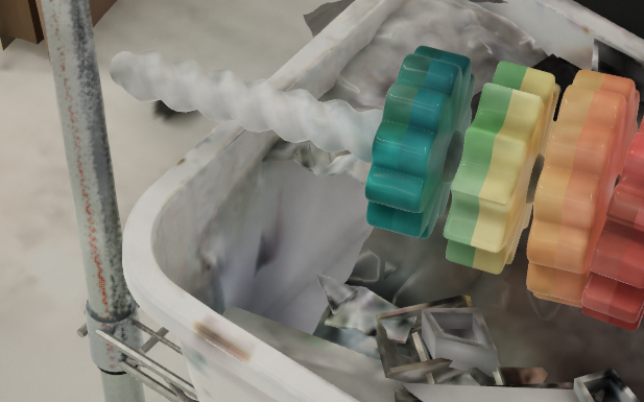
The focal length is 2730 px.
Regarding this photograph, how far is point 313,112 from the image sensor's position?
1445 mm

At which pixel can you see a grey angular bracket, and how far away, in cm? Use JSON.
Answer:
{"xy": [475, 347], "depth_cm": 139.0}

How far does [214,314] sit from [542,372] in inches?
6.84

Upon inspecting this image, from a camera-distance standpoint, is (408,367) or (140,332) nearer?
(408,367)

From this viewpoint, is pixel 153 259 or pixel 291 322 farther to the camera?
pixel 291 322

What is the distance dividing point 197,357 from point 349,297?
11.5 centimetres

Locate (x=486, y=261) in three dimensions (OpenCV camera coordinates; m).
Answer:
(0.086, 0.032, 1.429)

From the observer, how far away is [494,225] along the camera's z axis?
1403 mm

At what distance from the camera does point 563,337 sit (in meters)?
1.49

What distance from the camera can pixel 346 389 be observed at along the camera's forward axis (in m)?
1.41

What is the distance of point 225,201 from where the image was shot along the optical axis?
1524 mm

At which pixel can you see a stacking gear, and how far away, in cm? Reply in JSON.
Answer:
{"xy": [513, 100], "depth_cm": 140.0}

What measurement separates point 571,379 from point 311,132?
194mm

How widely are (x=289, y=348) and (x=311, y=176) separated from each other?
0.558 ft

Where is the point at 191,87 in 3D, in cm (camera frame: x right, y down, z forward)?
(-7.0, -6.1, 145.7)

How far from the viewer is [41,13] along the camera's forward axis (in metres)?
1.89

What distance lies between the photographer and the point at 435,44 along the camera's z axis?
5.166ft

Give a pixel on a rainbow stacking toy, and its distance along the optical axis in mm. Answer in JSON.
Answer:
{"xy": [223, 99], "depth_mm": 1456}

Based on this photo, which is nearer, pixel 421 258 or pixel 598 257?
pixel 598 257

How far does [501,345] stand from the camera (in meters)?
1.48
